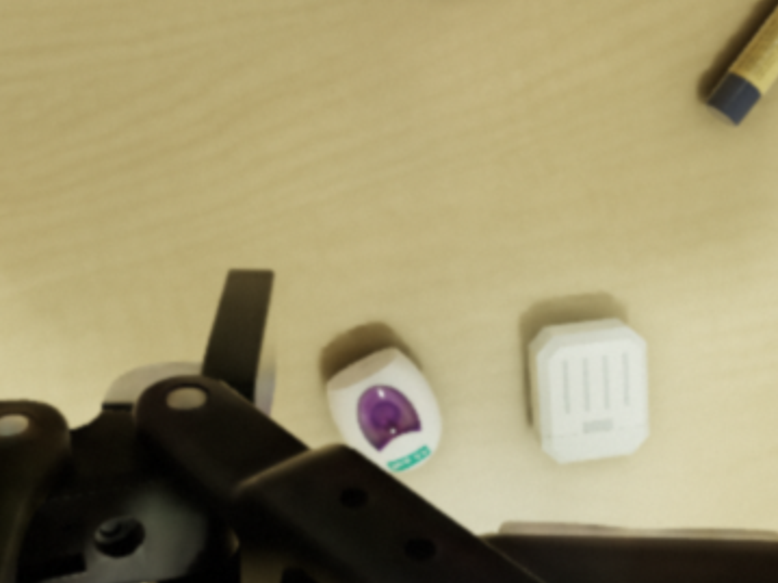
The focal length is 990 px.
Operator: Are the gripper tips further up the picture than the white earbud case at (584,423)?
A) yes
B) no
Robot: A)
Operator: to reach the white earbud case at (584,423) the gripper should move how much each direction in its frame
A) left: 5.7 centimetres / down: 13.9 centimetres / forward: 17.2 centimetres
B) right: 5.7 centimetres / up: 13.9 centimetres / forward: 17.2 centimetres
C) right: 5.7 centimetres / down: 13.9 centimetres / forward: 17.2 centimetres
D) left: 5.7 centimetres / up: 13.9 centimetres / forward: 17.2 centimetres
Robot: C)
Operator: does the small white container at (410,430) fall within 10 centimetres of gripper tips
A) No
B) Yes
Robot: A)
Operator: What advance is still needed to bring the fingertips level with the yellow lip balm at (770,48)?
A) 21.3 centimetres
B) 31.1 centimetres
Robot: A)
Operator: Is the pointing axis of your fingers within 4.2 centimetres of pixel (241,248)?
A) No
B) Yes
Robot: A)
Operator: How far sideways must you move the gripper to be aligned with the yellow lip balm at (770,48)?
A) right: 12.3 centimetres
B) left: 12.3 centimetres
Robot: A)
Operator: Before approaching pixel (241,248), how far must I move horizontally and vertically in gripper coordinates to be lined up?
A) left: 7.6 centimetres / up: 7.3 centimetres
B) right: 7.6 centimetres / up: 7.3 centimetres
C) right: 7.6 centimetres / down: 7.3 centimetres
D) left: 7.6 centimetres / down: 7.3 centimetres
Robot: D)
